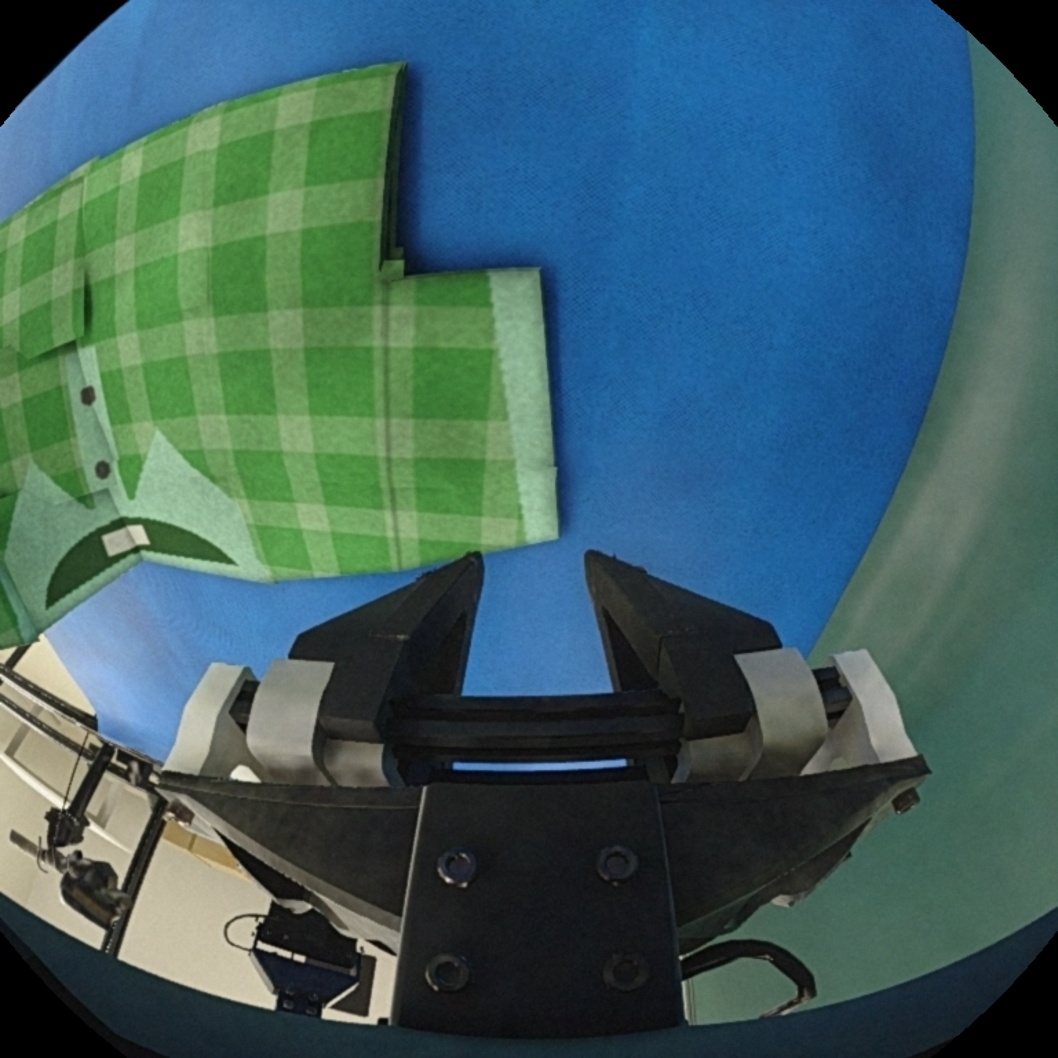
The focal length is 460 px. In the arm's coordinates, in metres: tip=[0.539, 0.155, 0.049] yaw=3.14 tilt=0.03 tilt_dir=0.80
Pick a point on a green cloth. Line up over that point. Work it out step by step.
Green cloth: at (244, 367)
Going straight down, the gripper lands at: (534, 519)
Offset right in the image ≈ -0.104 m
Offset up in the image ≈ 0.074 m
Image right, in the arm's axes = (cos(yaw), sin(yaw)) = (cos(3.14), sin(3.14)) = (-1.000, 0.002)
Image up, in the arm's axes = (-sin(yaw), cos(yaw)) = (-0.002, -1.000)
Move = offset right × image right + offset up × image up = -0.104 × (-1.000, 0.002) + 0.074 × (-0.002, -1.000) = (0.104, -0.074) m
Target = tip + move = (0.539, 0.155) + (0.104, -0.074) = (0.643, 0.081) m
Length of the move = √(0.104² + (-0.074)²) = 0.128 m
Lined up to begin with (within 0.02 m)? 0.128 ≥ 0.02, so no
